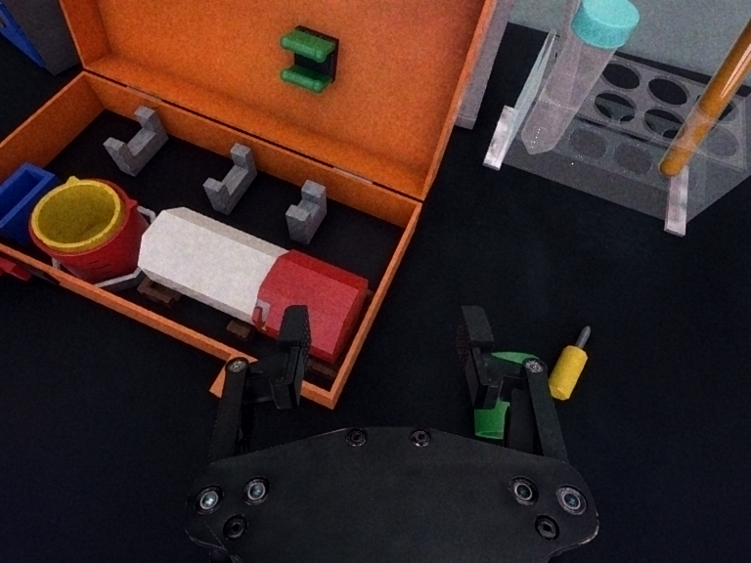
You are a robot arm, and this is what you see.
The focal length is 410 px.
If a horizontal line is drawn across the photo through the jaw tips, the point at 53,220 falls above it.
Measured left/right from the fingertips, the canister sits 109 millimeters left.
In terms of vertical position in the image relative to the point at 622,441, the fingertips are further up.
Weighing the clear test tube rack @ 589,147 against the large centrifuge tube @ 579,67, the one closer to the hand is the large centrifuge tube.
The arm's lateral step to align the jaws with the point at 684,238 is 248 millimeters right.
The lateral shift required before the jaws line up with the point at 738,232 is 298 millimeters right.
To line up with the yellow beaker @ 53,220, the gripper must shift left.
